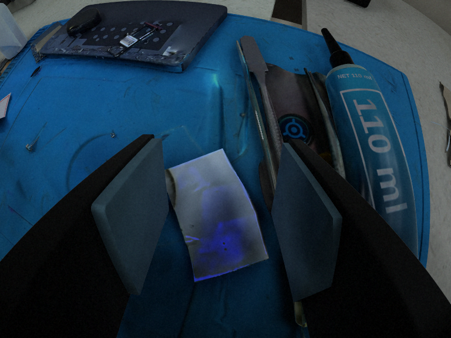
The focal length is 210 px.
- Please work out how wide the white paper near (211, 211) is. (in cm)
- 3.0 centimetres
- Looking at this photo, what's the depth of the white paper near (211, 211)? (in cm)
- 8.0 centimetres
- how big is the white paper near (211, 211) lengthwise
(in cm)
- 4.8 centimetres
